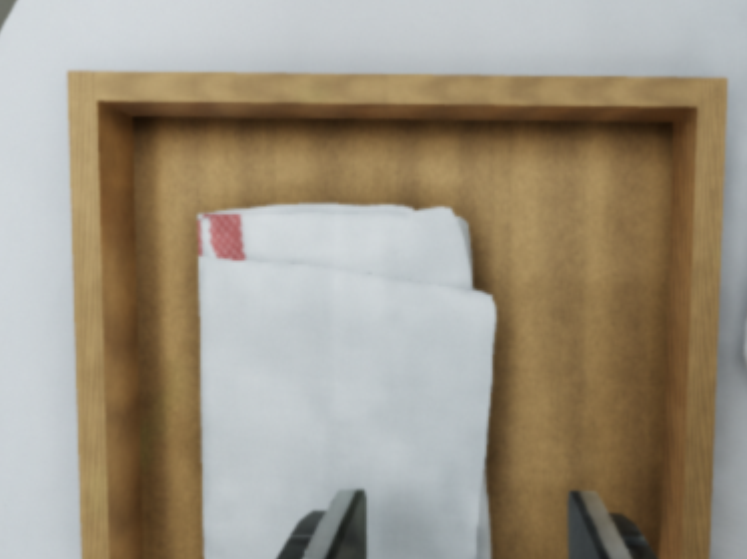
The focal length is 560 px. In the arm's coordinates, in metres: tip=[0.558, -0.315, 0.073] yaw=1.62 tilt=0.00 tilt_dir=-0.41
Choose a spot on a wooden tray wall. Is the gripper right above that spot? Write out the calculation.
Wooden tray wall: pixel (117, 433)
Going straight down, the gripper lands at: (463, 494)
Offset right in the picture ≈ -0.101 m
Offset up in the picture ≈ 0.017 m
Picture right, in the arm's axes = (cos(yaw), sin(yaw)) = (cos(1.62), sin(1.62)) = (-0.049, 0.999)
Picture up, in the arm's axes = (-sin(yaw), cos(yaw)) = (-0.999, -0.049)
Move = offset right * picture right + offset up * picture up = -0.101 * (-0.049, 0.999) + 0.017 * (-0.999, -0.049) = (-0.012, -0.102) m
Target = tip + move = (0.558, -0.315) + (-0.012, -0.102) = (0.546, -0.417) m
Length of the move = sqrt((-0.012)^2 + (-0.102)^2) = 0.103 m
Lined up (within 0.02 m)? 0.103 >= 0.02, so no
